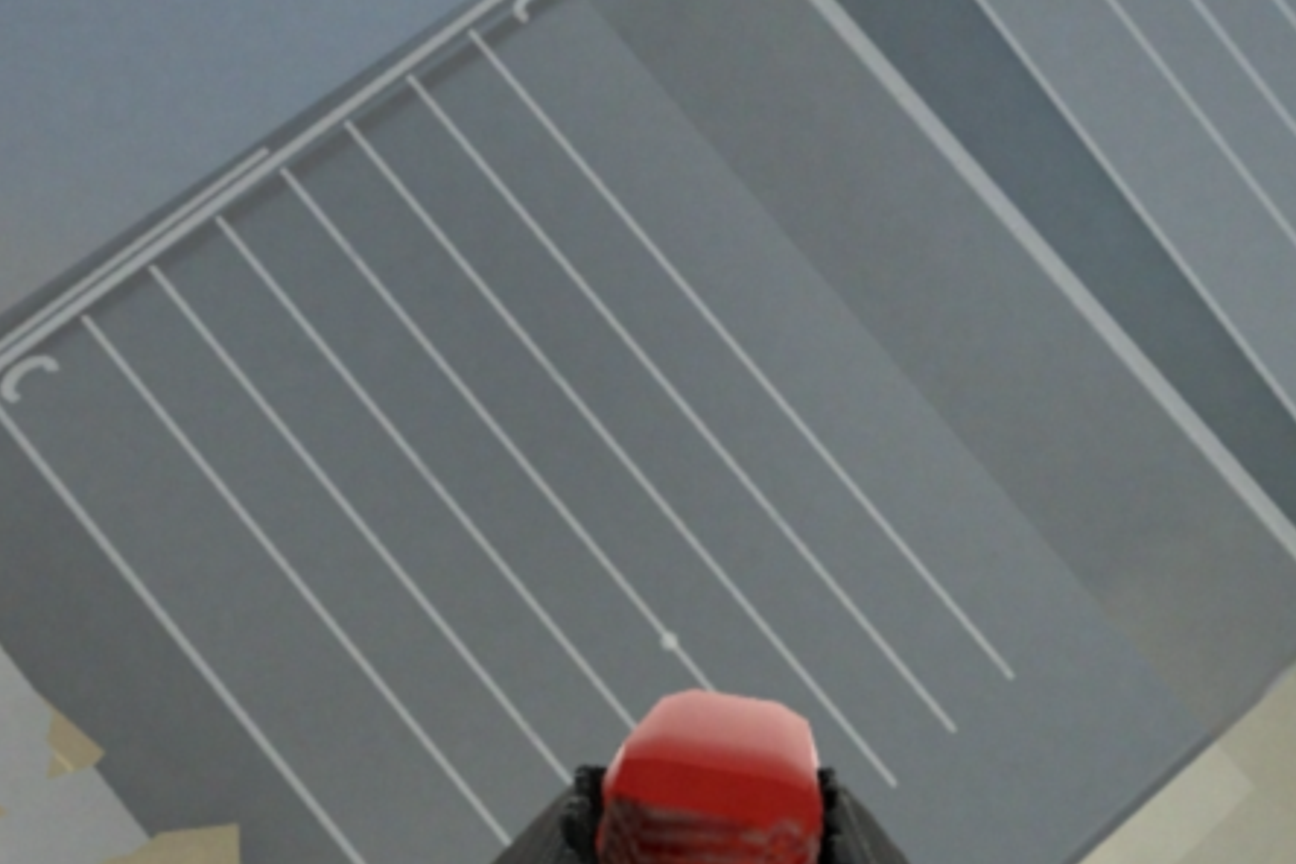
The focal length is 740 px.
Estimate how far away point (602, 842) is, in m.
0.075
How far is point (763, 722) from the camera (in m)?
0.091
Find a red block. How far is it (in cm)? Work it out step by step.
Location: (687, 786)
Endpoints: (604, 818), (819, 839)
Span in the image = √((819 − 604)² + (839 − 818)²) = 216 px
Physical span ≈ 2.2 cm
Distance from the camera = focal length × physical span ÷ span in the image = 740 × 2.2 ÷ 216 = 7.5 cm
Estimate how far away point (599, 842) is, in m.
0.075
